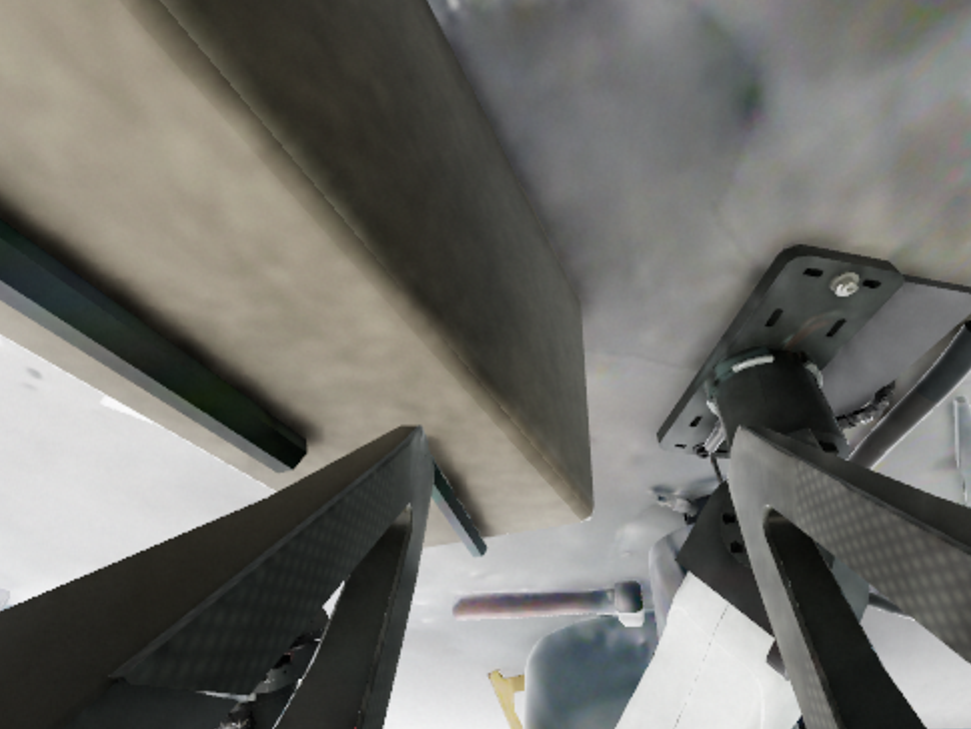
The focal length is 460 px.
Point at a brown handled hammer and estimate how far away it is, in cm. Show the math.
Position in the image: (627, 605)
Endpoints: (452, 603), (642, 603)
Span in the image = 642 - 452 = 190 px
Real span ≈ 26.4 cm
Distance from the camera = focal length × real span / span in the image = 460 × 26.4 / 190 = 63.9 cm
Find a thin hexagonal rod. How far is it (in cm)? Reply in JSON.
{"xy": [461, 527], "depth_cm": 17.9}
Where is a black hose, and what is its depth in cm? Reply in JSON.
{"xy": [925, 399], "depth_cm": 32.3}
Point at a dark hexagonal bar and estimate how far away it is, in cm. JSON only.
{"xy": [19, 281], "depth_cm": 9.3}
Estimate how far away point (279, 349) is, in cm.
12.0
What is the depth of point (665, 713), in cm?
21.2
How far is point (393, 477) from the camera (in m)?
0.065
